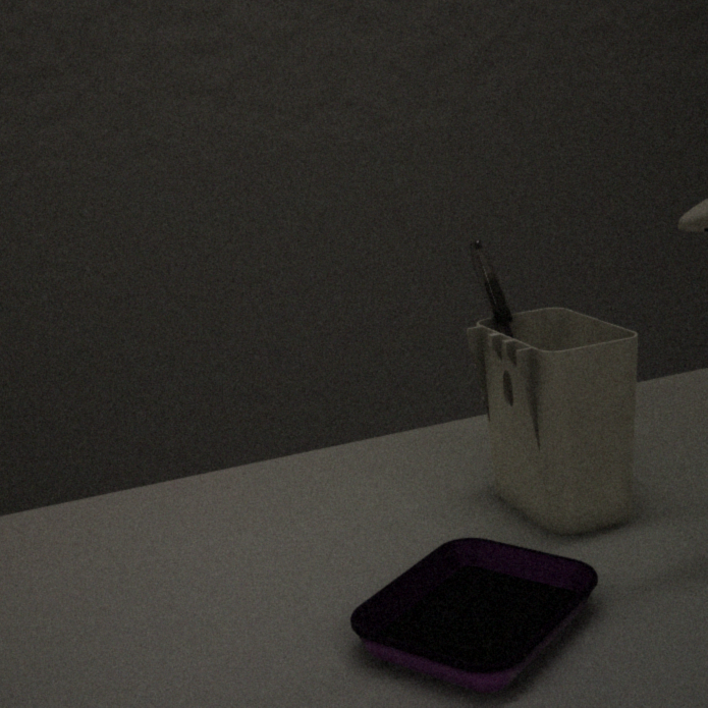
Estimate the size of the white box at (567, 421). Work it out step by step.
Actual span ≈ 14.2 cm
Endpoints: (547, 307), (587, 532)
Span in pixels = √((587 - 547)² + (532 - 307)²) = 229 px
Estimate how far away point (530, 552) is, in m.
0.54
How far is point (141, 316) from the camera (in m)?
1.18
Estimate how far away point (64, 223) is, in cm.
113.8
